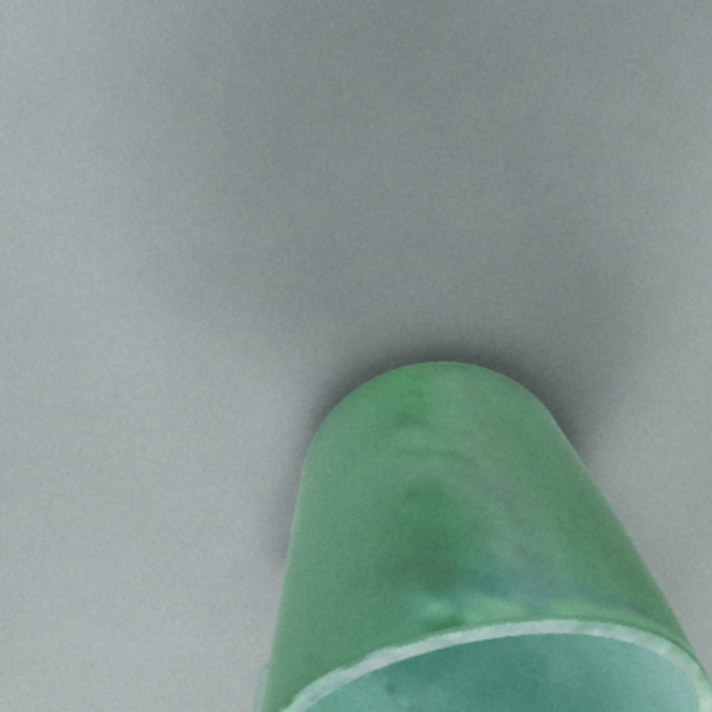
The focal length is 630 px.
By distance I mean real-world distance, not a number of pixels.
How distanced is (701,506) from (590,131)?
12.9 cm

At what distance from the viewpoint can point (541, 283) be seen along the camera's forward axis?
165 millimetres

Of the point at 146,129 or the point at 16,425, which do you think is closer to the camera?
the point at 146,129

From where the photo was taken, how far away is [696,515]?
193mm

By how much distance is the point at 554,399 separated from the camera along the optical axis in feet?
0.583

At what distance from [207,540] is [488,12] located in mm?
176

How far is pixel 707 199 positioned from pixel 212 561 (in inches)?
7.48

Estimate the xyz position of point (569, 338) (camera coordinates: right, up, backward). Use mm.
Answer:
(59, 6, -171)

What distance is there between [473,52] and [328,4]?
3.6cm

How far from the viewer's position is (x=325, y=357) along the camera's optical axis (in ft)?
0.569

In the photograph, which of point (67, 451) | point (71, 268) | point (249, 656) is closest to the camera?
point (71, 268)

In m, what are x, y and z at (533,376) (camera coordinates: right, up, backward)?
(0.050, -0.005, -0.175)

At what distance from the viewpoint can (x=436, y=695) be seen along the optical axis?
15.3 centimetres

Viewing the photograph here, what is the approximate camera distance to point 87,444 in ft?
0.601

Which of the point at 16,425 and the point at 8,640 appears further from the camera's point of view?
the point at 8,640

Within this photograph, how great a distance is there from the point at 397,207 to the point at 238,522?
0.355ft

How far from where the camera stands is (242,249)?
0.532 feet

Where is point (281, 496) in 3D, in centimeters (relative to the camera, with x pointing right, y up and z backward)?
(-2.3, -4.3, -19.0)

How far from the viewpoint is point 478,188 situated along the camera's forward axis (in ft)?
0.512

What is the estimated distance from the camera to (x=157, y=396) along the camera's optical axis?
0.177 m

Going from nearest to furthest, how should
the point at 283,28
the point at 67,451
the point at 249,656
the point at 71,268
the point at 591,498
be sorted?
the point at 591,498 < the point at 283,28 < the point at 71,268 < the point at 67,451 < the point at 249,656

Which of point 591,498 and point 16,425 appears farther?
point 16,425
